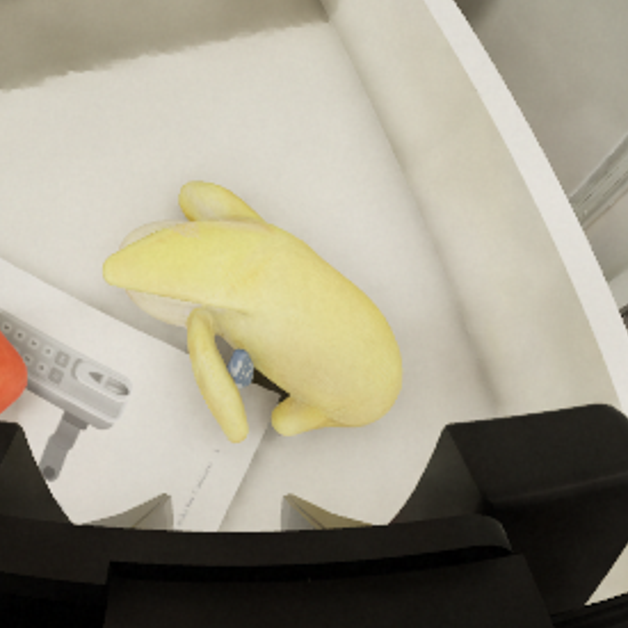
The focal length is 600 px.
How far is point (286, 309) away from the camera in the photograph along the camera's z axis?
0.21 m

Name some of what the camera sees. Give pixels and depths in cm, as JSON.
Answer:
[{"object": "pale yellow toy", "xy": [272, 307], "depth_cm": 21.3}]

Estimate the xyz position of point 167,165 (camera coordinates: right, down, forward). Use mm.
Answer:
(-72, -72, 282)

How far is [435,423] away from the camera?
0.869ft

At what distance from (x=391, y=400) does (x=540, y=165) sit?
0.10 meters

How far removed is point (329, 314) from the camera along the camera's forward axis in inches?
8.46

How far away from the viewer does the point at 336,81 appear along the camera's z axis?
1.009 feet

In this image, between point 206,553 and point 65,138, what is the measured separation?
0.29 metres

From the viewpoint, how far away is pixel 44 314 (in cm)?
25.0

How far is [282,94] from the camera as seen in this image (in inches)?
11.85

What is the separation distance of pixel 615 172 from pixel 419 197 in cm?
12.8

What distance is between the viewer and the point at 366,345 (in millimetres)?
218

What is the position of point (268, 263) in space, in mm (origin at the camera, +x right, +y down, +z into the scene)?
(-16, -18, 216)

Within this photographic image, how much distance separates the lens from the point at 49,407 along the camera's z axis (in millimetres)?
242
